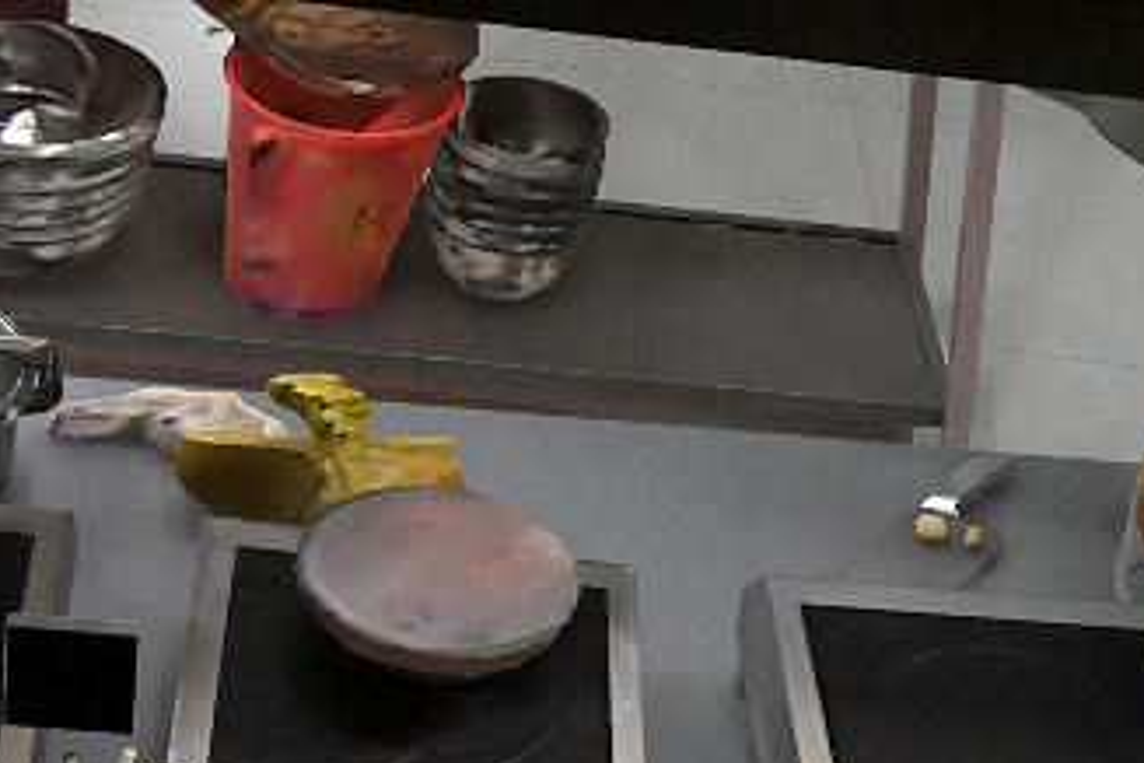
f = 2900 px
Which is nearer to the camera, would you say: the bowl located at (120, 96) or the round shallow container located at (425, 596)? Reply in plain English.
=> Between the bowl located at (120, 96) and the round shallow container located at (425, 596), the one that comes first in depth is the round shallow container.
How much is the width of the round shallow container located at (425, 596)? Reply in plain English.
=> The physical width of the round shallow container located at (425, 596) comes out to 0.22 m.
